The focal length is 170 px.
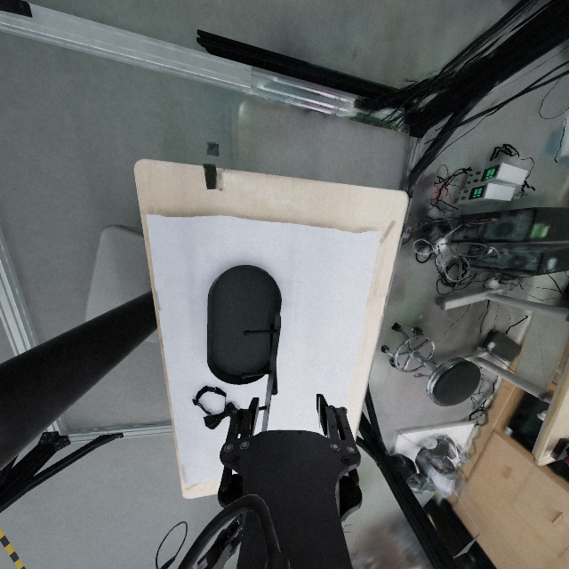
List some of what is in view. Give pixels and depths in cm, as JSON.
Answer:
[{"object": "black bow tie", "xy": [218, 418], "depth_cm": 45.8}, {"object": "black stand", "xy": [255, 316], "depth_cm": 40.5}]

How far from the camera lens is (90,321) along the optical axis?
411 millimetres

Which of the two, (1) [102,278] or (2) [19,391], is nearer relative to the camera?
(2) [19,391]

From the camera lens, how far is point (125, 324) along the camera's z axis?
444 millimetres

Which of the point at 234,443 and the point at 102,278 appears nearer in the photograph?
the point at 234,443

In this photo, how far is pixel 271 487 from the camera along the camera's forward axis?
3.37 inches

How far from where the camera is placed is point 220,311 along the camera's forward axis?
0.39m

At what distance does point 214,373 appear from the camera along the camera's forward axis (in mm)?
399

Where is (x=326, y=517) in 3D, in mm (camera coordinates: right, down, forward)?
(19, 104, 74)

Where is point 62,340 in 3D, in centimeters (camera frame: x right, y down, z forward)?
(-44.8, 11.2, 33.6)

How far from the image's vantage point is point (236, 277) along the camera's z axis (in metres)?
0.37

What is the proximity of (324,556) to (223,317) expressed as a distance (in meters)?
0.37

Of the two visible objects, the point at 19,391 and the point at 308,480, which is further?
the point at 19,391

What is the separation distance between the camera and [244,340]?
1.367 feet

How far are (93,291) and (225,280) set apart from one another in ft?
2.38

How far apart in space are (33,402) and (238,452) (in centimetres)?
38.9

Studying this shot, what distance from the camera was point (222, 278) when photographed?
369 mm

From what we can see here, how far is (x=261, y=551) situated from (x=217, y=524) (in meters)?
0.04
